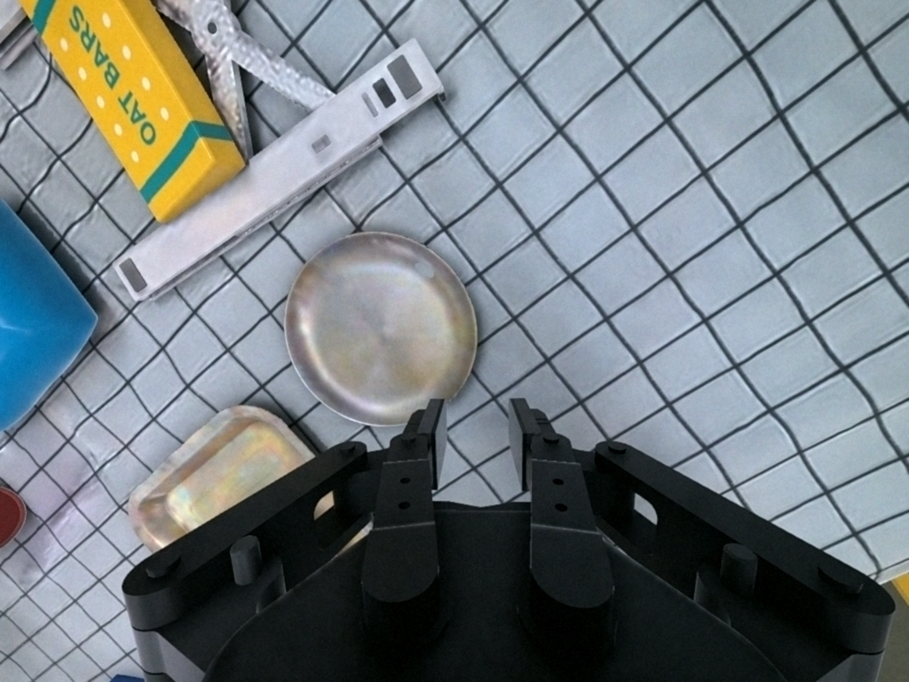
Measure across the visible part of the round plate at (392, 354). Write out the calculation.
Physical size ≈ 13.9 cm
Edges: (295, 370), (464, 285)
Size in the image = √((464 - 295)² + (370 - 285)²) = 189 px
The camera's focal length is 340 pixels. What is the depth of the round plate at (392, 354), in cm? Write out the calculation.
Distance = focal length · physical size / size in the image = 340 · 13.9 / 189 = 25.0 cm
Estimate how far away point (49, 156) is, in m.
0.252
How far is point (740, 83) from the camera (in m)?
0.191
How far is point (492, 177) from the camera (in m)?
0.221
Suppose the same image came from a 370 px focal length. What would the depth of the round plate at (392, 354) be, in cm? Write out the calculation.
Distance = focal length · physical size / size in the image = 370 · 13.9 / 189 = 27.2 cm
